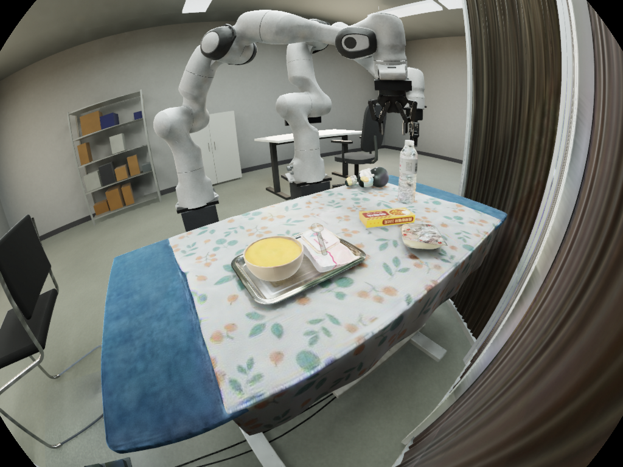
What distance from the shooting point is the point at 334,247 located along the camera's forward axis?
503 millimetres

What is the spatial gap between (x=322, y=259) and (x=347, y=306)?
0.11m

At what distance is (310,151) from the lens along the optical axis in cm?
100.2

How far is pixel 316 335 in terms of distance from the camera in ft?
1.16

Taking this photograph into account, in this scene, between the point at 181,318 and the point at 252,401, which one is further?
the point at 181,318

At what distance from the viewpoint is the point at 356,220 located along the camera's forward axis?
2.310 feet

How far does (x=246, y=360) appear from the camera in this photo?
31.1 centimetres

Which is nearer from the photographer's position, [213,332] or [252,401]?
[252,401]

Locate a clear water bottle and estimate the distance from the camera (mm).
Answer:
[406, 169], 743 mm

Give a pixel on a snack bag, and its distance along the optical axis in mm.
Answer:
(420, 237), 530 mm

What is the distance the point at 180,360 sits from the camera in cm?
30.6

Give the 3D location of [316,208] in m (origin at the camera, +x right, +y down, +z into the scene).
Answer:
(0.017, -0.082, 0.801)

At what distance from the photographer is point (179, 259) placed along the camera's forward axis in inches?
22.08

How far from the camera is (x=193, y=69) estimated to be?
0.62m

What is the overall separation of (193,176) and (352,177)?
2.030 ft

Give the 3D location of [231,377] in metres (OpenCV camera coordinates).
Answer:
(-0.106, 0.191, 0.281)

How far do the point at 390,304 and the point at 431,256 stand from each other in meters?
0.19

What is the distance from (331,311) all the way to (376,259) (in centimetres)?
18.2

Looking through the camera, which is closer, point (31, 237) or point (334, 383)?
point (334, 383)

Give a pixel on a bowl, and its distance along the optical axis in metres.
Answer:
[285, 261], 0.455 metres

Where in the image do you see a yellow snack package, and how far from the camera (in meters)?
(405,214), 0.665 meters
